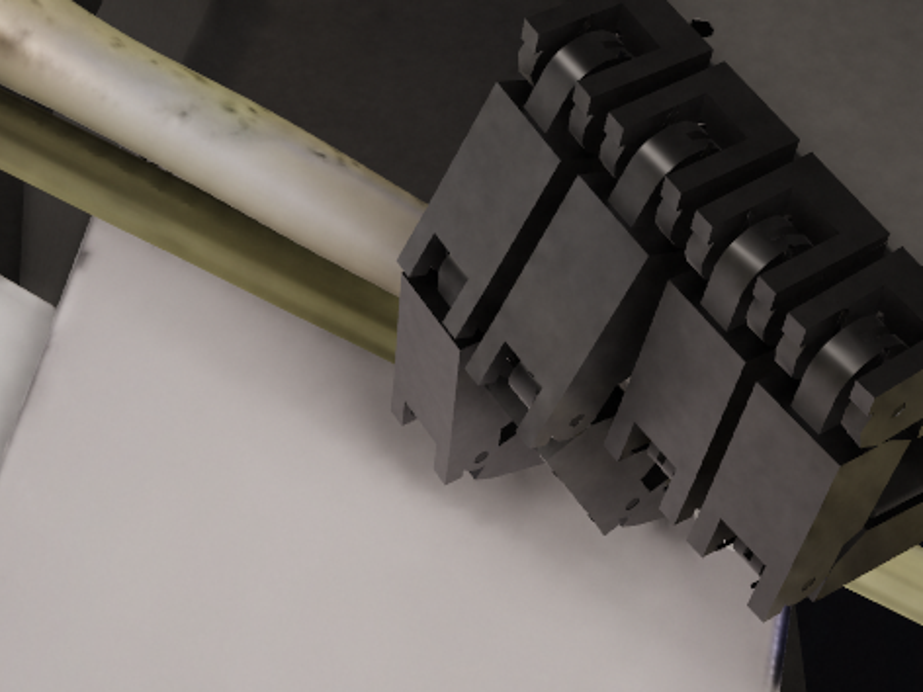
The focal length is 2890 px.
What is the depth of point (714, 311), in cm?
57.7
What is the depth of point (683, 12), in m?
0.60
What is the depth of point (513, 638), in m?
0.70
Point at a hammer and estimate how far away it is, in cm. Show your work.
Position in the image: (339, 223)
Edges: (120, 144), (166, 57)
Size in the image = sqrt((166 - 120)^2 + (144 - 57)^2) = 98 px
Actual size: about 2.5 cm
Depth = focal length * actual size / size in the image = 2890 * 2.5 / 98 = 73.7 cm
